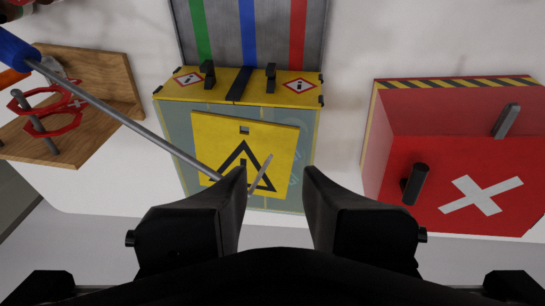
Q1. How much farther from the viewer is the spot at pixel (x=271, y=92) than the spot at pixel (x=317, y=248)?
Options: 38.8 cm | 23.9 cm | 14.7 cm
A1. 14.7 cm

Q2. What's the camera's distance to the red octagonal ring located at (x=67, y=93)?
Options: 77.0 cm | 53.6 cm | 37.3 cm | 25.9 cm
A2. 25.9 cm

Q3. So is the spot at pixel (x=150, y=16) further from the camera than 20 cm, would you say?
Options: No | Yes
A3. Yes

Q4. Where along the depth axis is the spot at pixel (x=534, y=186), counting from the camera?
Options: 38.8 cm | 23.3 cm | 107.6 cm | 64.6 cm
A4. 23.3 cm

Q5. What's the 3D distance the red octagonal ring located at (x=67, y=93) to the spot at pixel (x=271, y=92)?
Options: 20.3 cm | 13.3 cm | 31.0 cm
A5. 20.3 cm

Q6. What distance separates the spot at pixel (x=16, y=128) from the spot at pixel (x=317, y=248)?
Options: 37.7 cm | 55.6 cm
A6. 37.7 cm

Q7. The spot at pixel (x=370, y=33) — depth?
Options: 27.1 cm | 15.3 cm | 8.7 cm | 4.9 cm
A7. 27.1 cm

